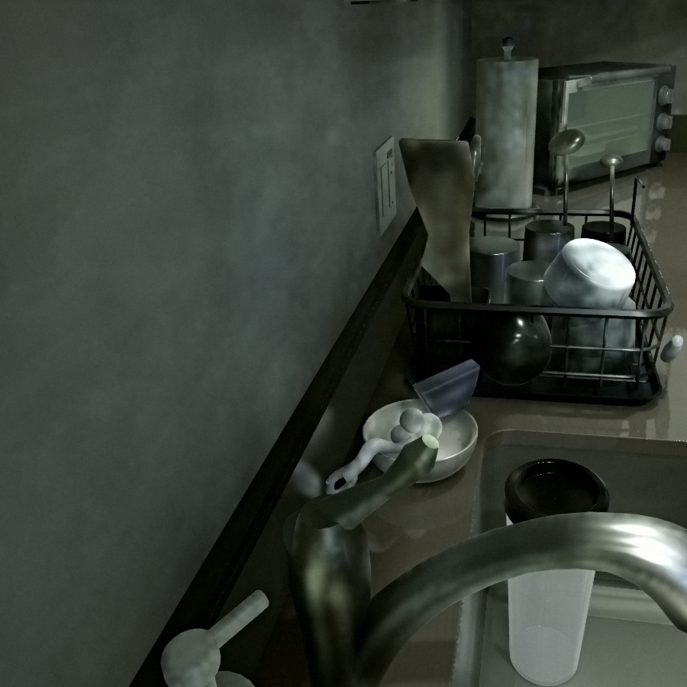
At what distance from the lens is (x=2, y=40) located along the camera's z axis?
27.8 cm

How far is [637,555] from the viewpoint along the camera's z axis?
1.146 feet

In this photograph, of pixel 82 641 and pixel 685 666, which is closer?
pixel 82 641

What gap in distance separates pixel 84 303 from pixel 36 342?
36 mm

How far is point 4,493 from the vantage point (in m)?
0.291

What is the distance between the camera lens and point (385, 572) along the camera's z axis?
0.594m

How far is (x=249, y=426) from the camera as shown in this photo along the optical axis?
0.534m

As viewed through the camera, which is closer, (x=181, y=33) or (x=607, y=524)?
(x=607, y=524)

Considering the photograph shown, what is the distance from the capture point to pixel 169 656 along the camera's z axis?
1.084 ft

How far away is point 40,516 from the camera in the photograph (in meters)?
0.311

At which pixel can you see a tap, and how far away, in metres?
[397,478], 0.375 metres

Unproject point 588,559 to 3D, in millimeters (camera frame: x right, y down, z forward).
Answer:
(127, 113, 357)

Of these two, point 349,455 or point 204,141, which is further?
point 349,455

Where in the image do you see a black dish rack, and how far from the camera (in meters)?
[545, 351], 0.780 meters

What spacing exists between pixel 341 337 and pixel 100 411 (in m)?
0.436

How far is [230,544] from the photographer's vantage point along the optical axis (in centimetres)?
48.7

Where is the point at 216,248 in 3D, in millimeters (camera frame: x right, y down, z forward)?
(-82, -62, 465)

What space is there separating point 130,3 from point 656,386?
69.4 cm

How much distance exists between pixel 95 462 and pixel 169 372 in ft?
0.261
